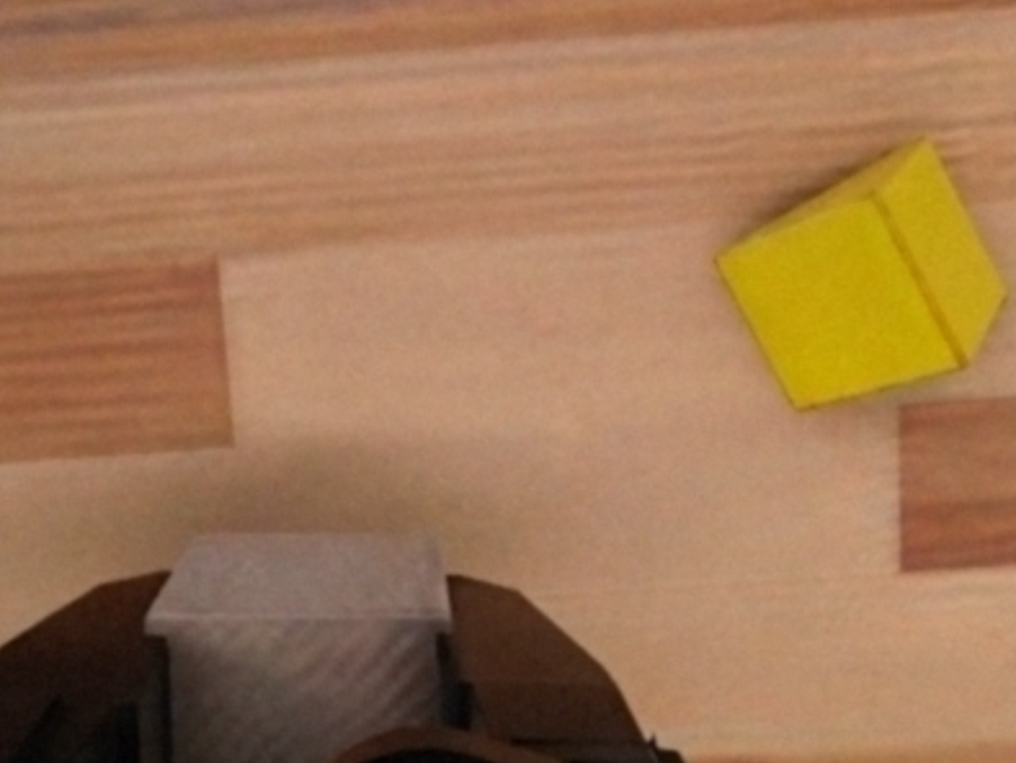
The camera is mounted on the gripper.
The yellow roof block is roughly 3.7 cm across.
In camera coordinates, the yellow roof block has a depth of 15.8 cm.
